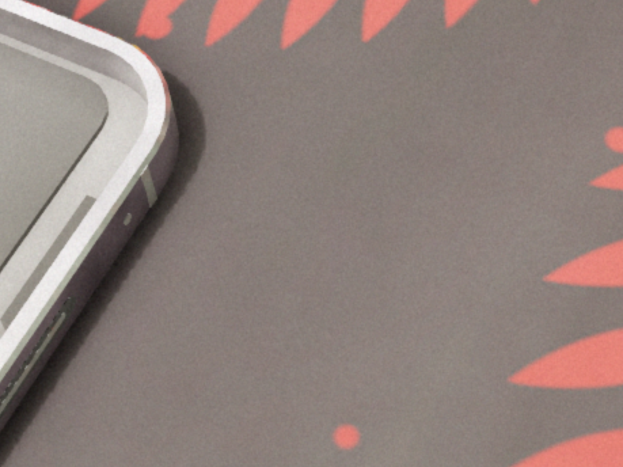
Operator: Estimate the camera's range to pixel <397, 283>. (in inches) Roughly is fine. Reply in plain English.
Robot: 6 inches, roughly.
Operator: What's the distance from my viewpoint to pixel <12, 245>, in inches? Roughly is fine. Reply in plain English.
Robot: About 6 inches.
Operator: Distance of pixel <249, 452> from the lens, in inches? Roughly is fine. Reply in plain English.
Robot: Looks like 6 inches.
